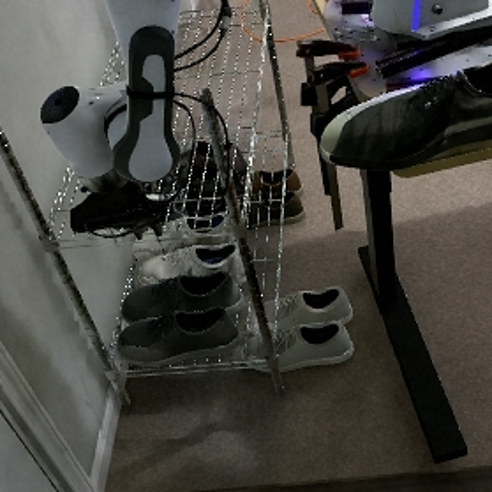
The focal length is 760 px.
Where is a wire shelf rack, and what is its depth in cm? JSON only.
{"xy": [92, 332], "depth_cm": 169.0}
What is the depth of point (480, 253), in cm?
217.5
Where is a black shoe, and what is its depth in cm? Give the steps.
Pixel: (387, 122)
Opposite edges: (416, 86), (438, 154)
Size in the image = sqrt((438 - 416)^2 + (154 - 86)^2) = 71 px
Actual size ≈ 10.5 cm
Depth = focal length * actual size / size in the image = 760 * 10.5 / 71 = 112.4 cm
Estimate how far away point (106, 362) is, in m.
1.77
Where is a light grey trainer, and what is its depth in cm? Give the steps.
Pixel: (318, 337)
Opposite edges: (310, 324), (317, 364)
Size in the image = sqrt((317 - 310)^2 + (364 - 324)^2) = 41 px
Actual size ≈ 10.3 cm
Depth = focal length * actual size / size in the image = 760 * 10.3 / 41 = 190.9 cm
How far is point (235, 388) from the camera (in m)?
1.90
